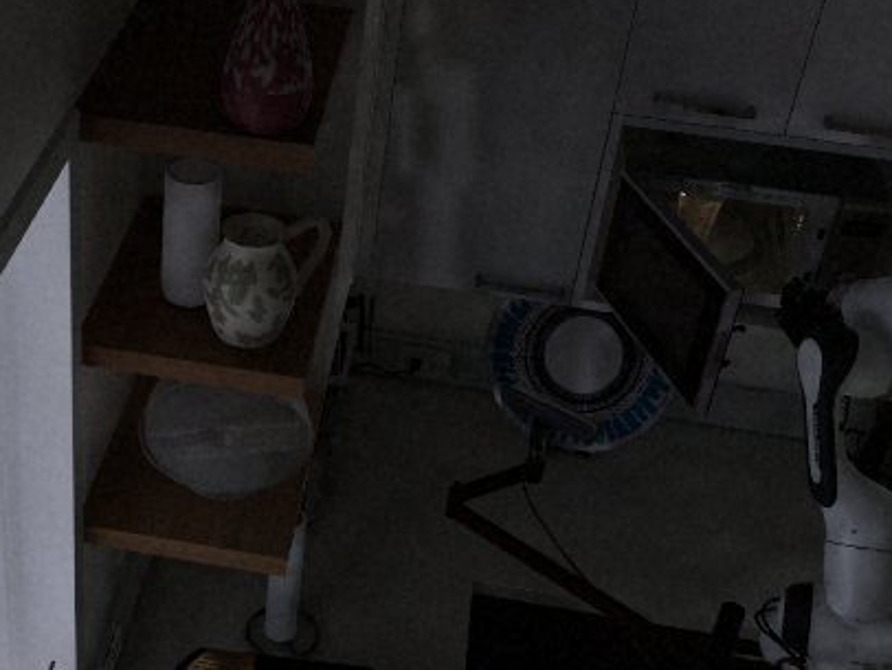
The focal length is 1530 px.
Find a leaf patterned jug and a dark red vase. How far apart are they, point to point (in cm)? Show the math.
Leaf patterned jug: at (262, 291), depth ≈ 208.7 cm
Dark red vase: at (280, 80), depth ≈ 185.7 cm
Gap across the image ≈ 24.9 cm
Depth gap = 208.7 - 185.7 = 23.0 cm
Total distance = √(gap across the image² + depth gap²) = √(24.9² + 23.0²) = 33.9 cm
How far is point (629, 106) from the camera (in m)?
2.70
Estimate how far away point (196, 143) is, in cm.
192.4
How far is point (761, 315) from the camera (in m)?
2.94
